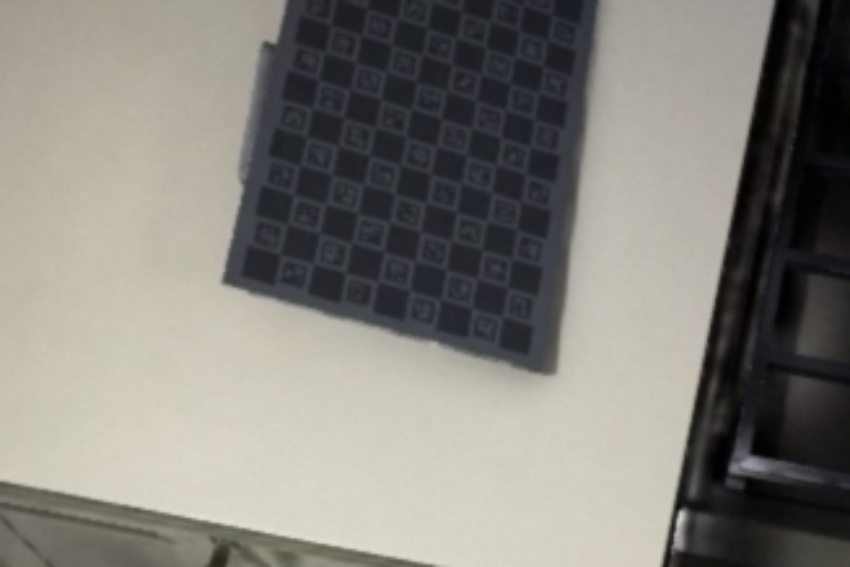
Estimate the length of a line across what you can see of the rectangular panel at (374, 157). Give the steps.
True size ≈ 19.6 cm
Opposite edges: (244, 137), (570, 187)
Apparent size = √((570 - 244)² + (187 - 137)²) = 330 px
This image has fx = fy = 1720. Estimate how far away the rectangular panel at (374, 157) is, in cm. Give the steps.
Distance from the camera = focal length × true size / apparent size = 1720 × 19.6 / 330 = 102.2 cm
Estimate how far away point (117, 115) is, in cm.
107.7
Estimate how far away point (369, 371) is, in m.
1.025
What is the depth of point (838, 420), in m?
1.023
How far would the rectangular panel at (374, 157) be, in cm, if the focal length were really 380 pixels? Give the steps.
Distance from the camera = focal length × true size / apparent size = 380 × 19.6 / 330 = 22.6 cm
